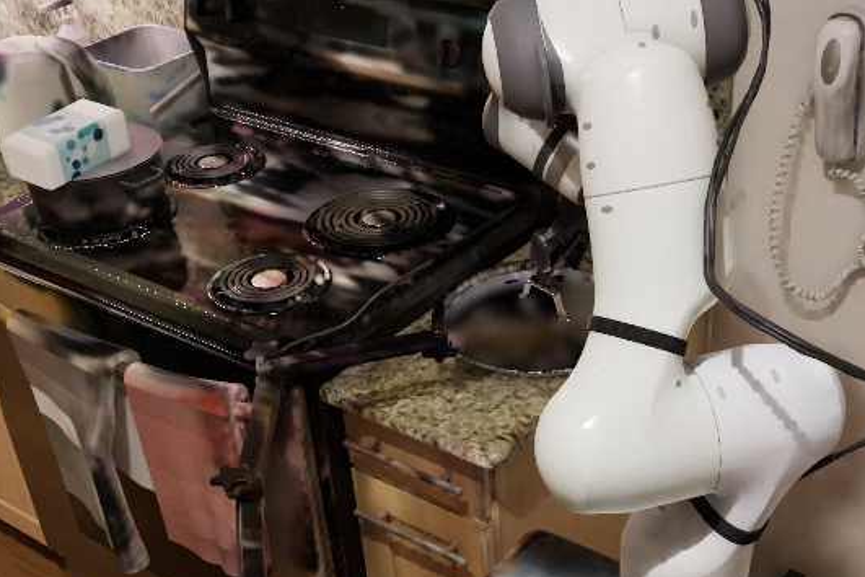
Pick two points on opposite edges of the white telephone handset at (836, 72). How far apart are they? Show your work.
True span ≈ 19.2 cm
Edges: (829, 161), (841, 16)
Span in the image = √((841 - 829)² + (161 - 16)²) = 145 px
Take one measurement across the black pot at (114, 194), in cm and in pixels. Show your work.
True span ≈ 19.5 cm
Edges: (39, 214), (164, 181)
Span in the image = √((164 - 39)² + (214 - 181)²) = 129 px
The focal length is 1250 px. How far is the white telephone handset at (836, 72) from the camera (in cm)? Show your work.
Distance = focal length · true span / span in the image = 1250 · 19.2 / 145 = 165.5 cm
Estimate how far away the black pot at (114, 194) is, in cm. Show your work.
Distance = focal length · true span / span in the image = 1250 · 19.5 / 129 = 189.0 cm
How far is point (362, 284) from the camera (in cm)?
178.2
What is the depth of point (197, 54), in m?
2.277
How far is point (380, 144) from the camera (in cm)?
212.1
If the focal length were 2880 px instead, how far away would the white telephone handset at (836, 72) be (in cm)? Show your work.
Distance = focal length · true span / span in the image = 2880 · 19.2 / 145 = 381.4 cm
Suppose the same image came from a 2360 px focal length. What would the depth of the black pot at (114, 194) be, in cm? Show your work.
Distance = focal length · true span / span in the image = 2360 · 19.5 / 129 = 356.7 cm
